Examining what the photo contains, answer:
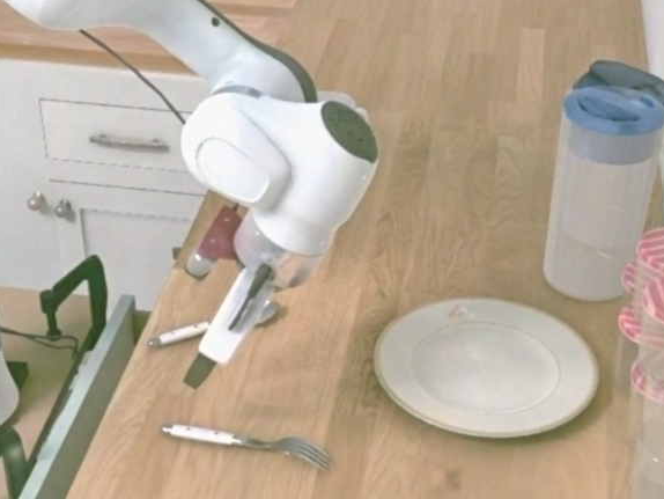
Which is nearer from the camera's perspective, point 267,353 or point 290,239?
point 290,239

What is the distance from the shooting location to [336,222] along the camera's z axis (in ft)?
3.963

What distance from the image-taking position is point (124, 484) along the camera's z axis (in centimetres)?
130.3

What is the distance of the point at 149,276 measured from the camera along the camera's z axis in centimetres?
242.8

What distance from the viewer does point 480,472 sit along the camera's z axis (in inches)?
52.25

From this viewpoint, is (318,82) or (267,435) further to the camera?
(318,82)

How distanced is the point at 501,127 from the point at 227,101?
88.4 centimetres

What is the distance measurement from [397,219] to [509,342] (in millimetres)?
313

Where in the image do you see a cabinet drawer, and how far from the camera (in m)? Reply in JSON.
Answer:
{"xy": [101, 130], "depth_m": 2.259}

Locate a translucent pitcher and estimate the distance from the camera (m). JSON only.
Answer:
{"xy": [599, 232], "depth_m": 1.531}

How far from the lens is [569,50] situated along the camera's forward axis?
87.85 inches

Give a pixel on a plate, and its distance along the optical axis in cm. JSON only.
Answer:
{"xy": [493, 383], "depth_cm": 144.1}

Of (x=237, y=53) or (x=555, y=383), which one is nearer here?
(x=237, y=53)

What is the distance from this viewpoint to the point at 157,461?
1.333 metres

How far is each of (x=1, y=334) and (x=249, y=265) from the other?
24.96 inches

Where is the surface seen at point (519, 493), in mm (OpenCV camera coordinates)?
(196, 254, 1302)

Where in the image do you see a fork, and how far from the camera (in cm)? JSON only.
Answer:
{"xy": [204, 435], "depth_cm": 135.0}

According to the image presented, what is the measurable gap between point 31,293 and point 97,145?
1.706 feet

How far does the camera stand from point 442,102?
6.737 ft

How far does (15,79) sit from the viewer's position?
2231 mm

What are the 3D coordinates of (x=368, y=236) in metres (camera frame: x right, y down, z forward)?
(0.049, -0.017, 1.712)
